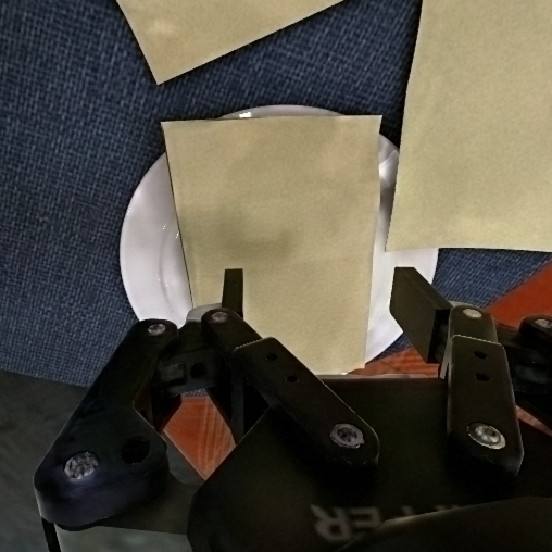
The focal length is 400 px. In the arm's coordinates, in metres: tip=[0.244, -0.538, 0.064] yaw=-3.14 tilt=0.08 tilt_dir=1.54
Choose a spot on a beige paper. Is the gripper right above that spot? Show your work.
Beige paper: pixel (517, 171)
Spot straight below the gripper: (300, 240)
Gap right in the picture ≈ 0.118 m
Gap up in the picture ≈ 0.033 m
Picture right, in the arm's axes = (cos(yaw), sin(yaw)) = (cos(-3.14), sin(-3.14)) = (-1.000, -0.002)
Picture up, in the arm's axes = (-sin(yaw), cos(yaw)) = (0.002, -1.000)
Move = gap right × picture right + gap up × picture up = 0.118 × (-1.000, -0.002) + 0.033 × (0.002, -1.000) = (-0.118, -0.033) m
Target = tip + move = (0.244, -0.538) + (-0.118, -0.033) = (0.126, -0.571) m
Distance to move = √((-0.118)² + (-0.033)²) = 0.123 m
Lined up (within 0.02 m)? 0.123 ≥ 0.02, so no
